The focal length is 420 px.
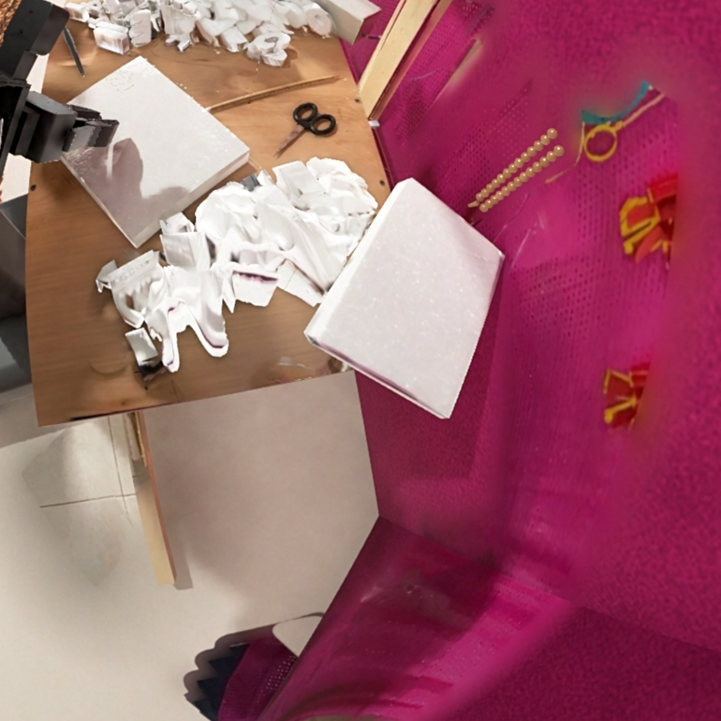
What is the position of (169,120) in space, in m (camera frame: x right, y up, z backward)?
(-0.241, 0.313, -0.445)

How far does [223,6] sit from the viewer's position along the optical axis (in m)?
0.478

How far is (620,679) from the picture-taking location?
0.341 metres

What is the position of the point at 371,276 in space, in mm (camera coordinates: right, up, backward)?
(13, 93, -462)

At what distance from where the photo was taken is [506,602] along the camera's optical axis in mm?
593

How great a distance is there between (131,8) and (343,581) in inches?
55.77

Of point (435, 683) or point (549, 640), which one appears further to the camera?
point (435, 683)

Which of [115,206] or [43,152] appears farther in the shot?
[115,206]

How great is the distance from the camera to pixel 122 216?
1.346 feet

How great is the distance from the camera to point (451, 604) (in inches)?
27.47

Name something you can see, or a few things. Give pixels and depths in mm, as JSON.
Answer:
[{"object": "thick white slab", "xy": [440, 303], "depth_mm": 495}]

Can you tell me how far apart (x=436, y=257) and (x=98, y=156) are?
0.445 metres

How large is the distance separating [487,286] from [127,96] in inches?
21.74

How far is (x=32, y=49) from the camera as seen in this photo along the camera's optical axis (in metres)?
0.200

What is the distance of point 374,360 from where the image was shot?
0.445 meters

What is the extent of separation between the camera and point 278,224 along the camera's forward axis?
427 millimetres

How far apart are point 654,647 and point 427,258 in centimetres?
55.9

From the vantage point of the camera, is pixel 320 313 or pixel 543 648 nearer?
pixel 320 313
